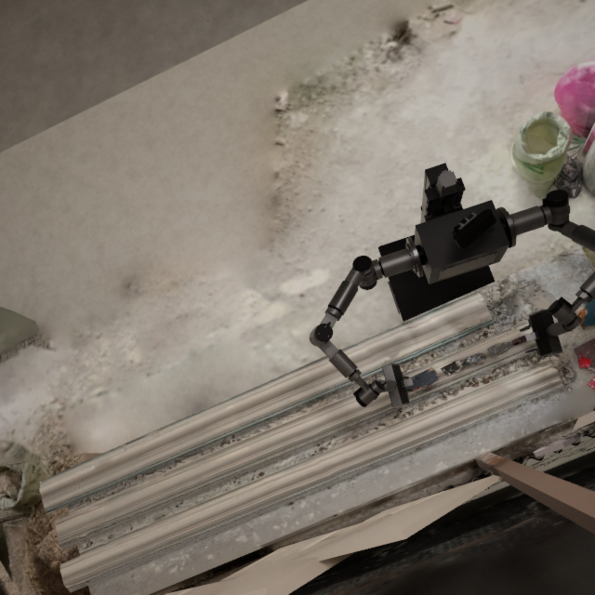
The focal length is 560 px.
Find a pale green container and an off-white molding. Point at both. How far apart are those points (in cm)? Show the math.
Pale green container: pixel (536, 153), depth: about 300.0 cm
Off-white molding: pixel (127, 500), depth: about 243.5 cm
Offset in the image plane: about 258.9 cm
Depth offset = 300.0 - 243.5 = 56.5 cm
Distance = sqrt(offset in the image plane^2 + depth offset^2) = sqrt(258.9^2 + 56.5^2) = 265.0 cm
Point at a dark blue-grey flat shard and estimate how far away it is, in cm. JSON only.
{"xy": [419, 382], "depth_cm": 228.9}
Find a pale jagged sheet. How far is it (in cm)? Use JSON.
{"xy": [429, 508], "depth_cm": 155.4}
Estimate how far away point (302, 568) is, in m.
1.522
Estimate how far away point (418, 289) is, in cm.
292.1
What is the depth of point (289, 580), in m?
1.474
